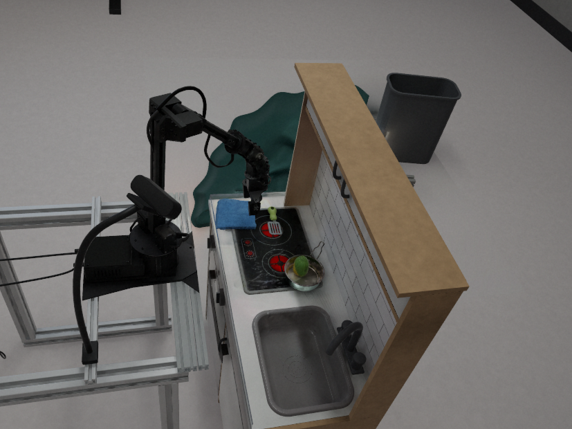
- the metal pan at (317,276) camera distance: 1.24 metres.
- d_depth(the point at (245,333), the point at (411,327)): 0.33 metres.
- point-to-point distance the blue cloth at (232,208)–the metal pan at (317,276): 0.30 metres.
